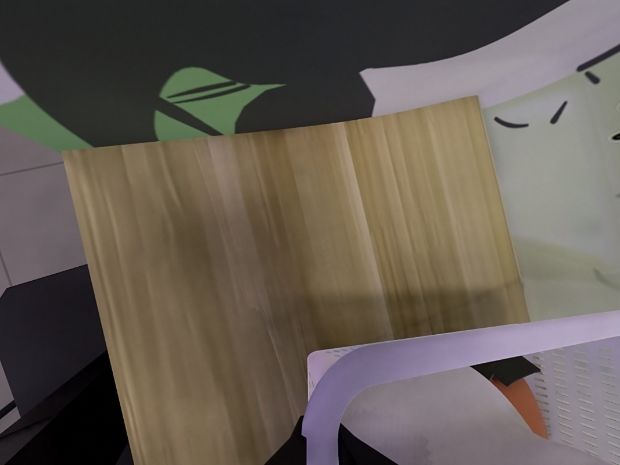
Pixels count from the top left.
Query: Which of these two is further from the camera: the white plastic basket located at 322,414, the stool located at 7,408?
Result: When the white plastic basket located at 322,414 and the stool located at 7,408 are compared by camera distance, the farther is the stool.
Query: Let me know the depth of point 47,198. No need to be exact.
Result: Point 47,198 lies at roughly 30 inches from the camera.
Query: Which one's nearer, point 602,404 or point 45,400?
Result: Measured from the camera, the closer of point 602,404 and point 45,400 is point 602,404.
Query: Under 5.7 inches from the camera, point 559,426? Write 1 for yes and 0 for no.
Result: 0
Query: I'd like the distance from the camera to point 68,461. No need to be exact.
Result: The z-distance from the camera to point 68,461 is 13 inches.
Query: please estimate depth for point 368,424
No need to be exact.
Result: The scene depth at point 368,424 is 6 inches.
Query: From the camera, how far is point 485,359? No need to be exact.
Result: Point 485,359 has a depth from the camera of 6 inches.
